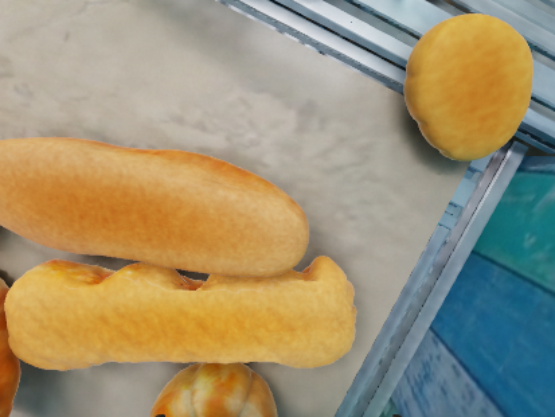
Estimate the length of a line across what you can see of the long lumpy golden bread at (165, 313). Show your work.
True span: about 21.0 cm
Edge pixels: (5, 315), (357, 311)
Span in pixels = sqrt((357 - 5)^2 + (315 - 311)^2) = 352 px
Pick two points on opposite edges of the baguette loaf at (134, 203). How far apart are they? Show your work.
True span: about 6.4 cm
Edge pixels: (126, 259), (143, 149)
Span in pixels = sqrt((143 - 126)^2 + (259 - 149)^2) = 111 px
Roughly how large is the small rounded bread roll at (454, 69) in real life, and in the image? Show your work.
True span: about 7.8 cm
Edge pixels: (422, 36), (515, 130)
Span in pixels = sqrt((515 - 422)^2 + (130 - 36)^2) = 132 px
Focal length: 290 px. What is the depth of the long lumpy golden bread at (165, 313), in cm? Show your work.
Depth = focal length * true span / span in pixels = 290 * 21.0 / 352 = 17.3 cm
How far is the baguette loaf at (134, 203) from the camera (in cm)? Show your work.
Depth = focal length * true span / span in pixels = 290 * 6.4 / 111 = 16.7 cm
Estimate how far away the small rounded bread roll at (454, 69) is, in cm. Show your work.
Depth = focal length * true span / span in pixels = 290 * 7.8 / 132 = 17.1 cm
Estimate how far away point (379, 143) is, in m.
0.204
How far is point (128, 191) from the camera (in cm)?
15.5
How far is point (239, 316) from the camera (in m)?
0.178
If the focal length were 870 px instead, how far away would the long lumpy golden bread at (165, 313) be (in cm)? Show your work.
Depth = focal length * true span / span in pixels = 870 * 21.0 / 352 = 51.9 cm
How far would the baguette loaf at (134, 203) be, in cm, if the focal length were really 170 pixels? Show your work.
Depth = focal length * true span / span in pixels = 170 * 6.4 / 111 = 9.8 cm
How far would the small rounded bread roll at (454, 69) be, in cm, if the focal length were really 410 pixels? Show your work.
Depth = focal length * true span / span in pixels = 410 * 7.8 / 132 = 24.2 cm
